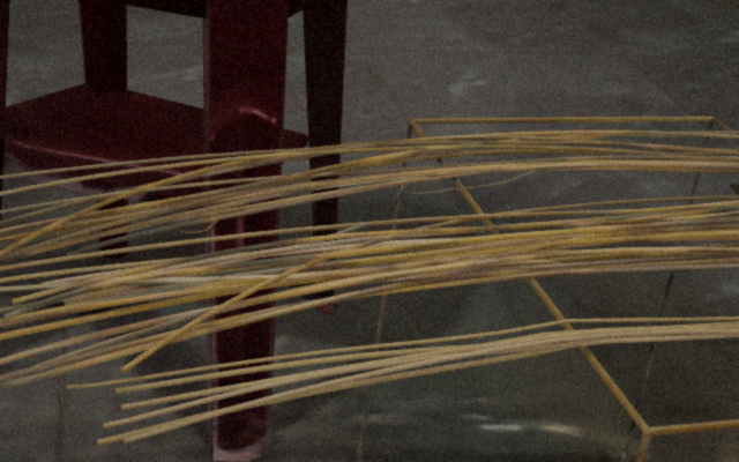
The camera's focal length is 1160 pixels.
Comparing the surface at x=268, y=17 and the surface at x=639, y=328, the more distant object is the surface at x=268, y=17.
The camera sees the thin yellowish-brown rod at x=617, y=394 at a depth of 17.0 in.
The distance from the camera to the surface at x=240, y=341 is 40.7 in.
When the surface at x=253, y=288 and the surface at x=715, y=165 are compared by camera distance, the farther is the surface at x=715, y=165.
The camera is separated from the surface at x=14, y=120 by 45.9 in.
The distance between the camera and the surface at x=232, y=350 comes out to 40.8 in.
